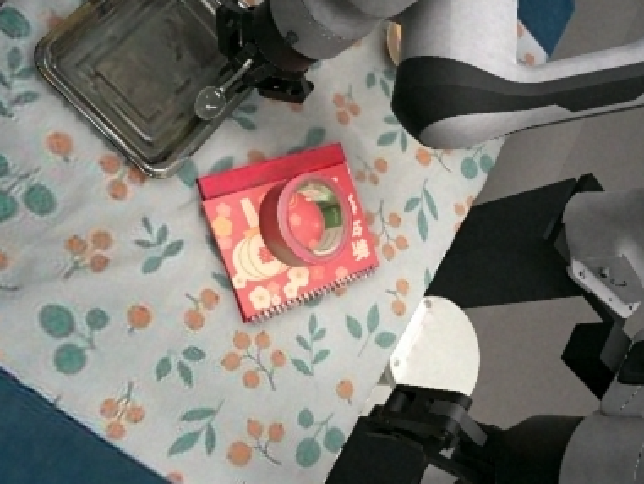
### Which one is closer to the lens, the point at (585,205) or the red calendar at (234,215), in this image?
The red calendar at (234,215).

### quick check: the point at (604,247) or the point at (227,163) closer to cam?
The point at (227,163).

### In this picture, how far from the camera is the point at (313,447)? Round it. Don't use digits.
Seventy-nine centimetres.

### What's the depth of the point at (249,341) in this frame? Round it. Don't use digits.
Seventy-six centimetres.

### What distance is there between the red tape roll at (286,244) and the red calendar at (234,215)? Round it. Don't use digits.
Seven centimetres.

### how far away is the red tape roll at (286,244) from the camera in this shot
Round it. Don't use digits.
Seventy-five centimetres.

